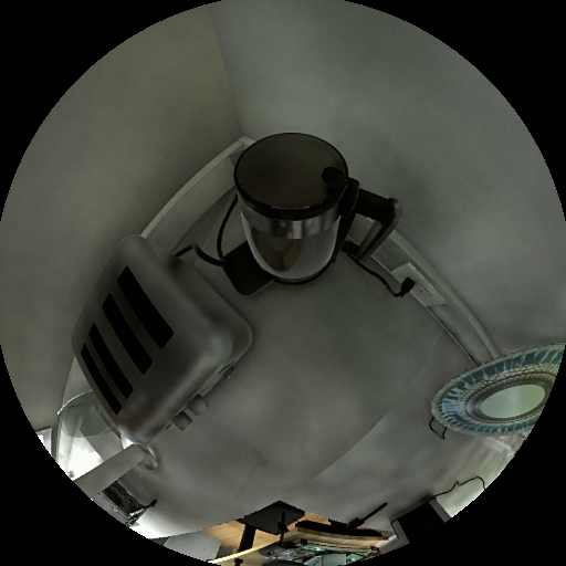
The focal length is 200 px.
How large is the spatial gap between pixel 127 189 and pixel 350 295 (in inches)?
19.17

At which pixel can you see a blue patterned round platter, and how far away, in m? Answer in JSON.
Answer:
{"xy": [468, 409], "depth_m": 0.250}

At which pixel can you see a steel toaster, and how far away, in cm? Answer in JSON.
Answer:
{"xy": [147, 376], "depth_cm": 20.2}

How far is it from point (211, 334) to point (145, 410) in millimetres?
166

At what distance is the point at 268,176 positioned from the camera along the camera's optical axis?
0.573 feet

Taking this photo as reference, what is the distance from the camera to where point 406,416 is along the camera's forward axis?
0.34 metres

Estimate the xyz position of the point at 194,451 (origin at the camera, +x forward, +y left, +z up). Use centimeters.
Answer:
(35.0, 23.1, -43.8)

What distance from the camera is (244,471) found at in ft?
1.10

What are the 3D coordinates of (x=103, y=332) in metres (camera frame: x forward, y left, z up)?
(0.216, 0.281, -0.077)

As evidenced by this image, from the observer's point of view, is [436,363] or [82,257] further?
[436,363]

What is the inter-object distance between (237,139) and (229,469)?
81.4cm

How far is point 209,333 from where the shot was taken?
0.21 metres

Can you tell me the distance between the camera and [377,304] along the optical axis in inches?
15.61

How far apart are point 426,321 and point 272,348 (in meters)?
0.36

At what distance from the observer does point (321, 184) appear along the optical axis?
0.560ft

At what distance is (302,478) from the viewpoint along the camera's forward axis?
1.069 ft

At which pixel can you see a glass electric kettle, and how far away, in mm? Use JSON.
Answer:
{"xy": [299, 203], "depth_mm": 169}

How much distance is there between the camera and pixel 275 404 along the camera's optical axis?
1.215 ft

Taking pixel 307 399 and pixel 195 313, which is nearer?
pixel 195 313

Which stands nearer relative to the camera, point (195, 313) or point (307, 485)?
point (195, 313)
